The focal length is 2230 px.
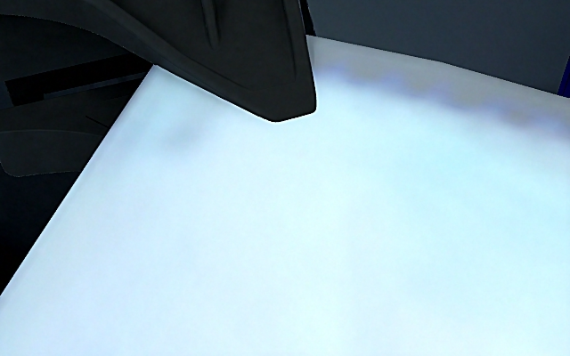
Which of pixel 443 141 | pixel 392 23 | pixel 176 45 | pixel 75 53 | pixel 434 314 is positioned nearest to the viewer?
pixel 434 314

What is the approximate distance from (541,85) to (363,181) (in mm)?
1382

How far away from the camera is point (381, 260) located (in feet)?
1.754

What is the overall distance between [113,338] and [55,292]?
0.90 inches

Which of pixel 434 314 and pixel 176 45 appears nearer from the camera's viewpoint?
pixel 434 314

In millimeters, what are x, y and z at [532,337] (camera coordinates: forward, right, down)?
(510, 57, 37)

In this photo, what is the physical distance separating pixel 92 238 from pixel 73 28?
10.6cm

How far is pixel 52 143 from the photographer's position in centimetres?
65.6

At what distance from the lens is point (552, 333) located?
0.509 metres

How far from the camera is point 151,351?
53.2 centimetres

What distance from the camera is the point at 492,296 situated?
1.707 feet

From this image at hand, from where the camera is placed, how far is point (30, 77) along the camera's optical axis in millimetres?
667

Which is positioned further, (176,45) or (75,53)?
(75,53)

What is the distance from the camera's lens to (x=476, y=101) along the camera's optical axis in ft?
1.840

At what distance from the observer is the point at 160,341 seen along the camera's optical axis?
53.3 centimetres

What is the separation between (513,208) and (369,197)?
0.119 feet

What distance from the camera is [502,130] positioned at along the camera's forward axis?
0.553 metres

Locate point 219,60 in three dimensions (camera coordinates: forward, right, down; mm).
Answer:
(587, -17, -31)

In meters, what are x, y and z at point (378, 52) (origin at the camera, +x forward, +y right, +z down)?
(0.580, 0.024, -0.033)

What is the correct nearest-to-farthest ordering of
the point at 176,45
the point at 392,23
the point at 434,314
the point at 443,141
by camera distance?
1. the point at 434,314
2. the point at 443,141
3. the point at 176,45
4. the point at 392,23

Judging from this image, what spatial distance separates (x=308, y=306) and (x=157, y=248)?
0.045 m

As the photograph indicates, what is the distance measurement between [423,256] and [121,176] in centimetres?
8.6

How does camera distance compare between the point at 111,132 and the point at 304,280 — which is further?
the point at 111,132
